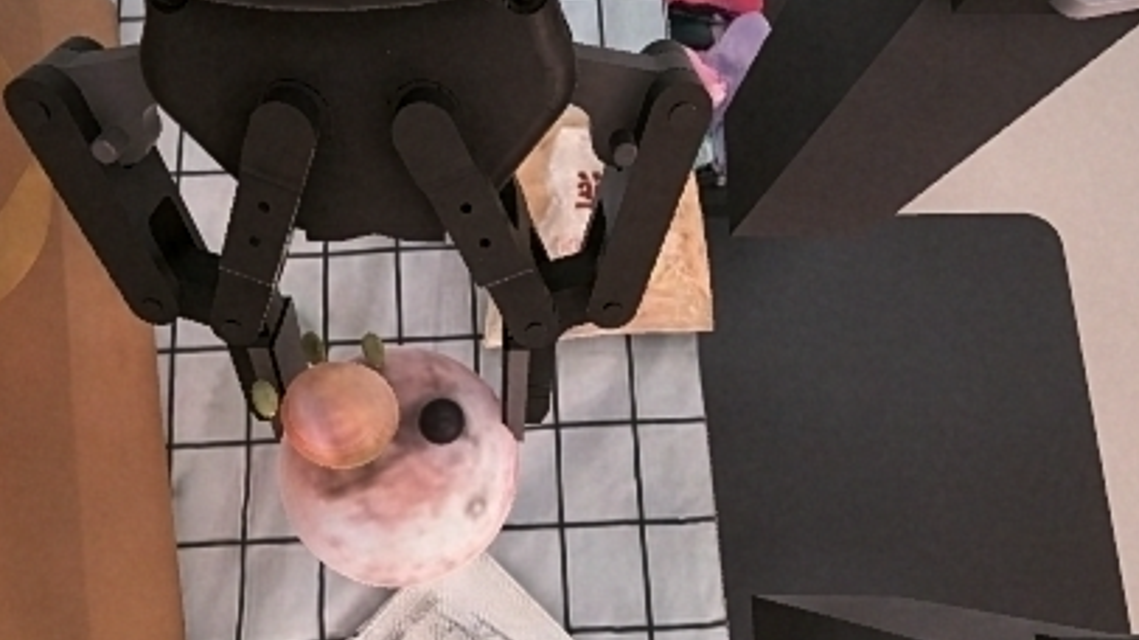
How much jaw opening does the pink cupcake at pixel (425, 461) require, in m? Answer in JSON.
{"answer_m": 0.064}
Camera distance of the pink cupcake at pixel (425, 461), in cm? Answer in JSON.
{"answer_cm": 18.5}
